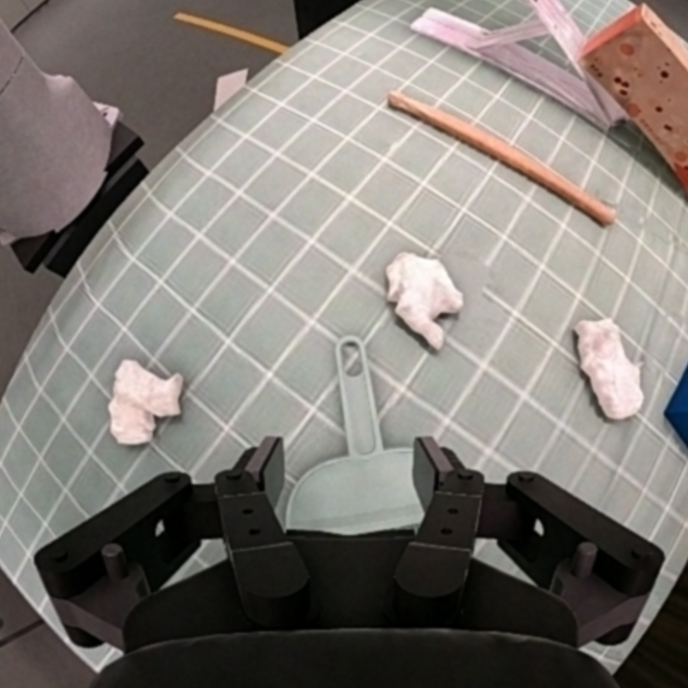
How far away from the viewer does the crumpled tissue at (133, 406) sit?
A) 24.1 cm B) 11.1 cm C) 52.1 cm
A
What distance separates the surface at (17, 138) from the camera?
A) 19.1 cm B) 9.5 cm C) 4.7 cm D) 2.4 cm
A
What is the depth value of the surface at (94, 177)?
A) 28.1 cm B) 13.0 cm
A
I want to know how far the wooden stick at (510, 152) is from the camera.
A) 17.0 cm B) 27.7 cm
B
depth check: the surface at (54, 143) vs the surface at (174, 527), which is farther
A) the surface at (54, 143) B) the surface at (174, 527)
A
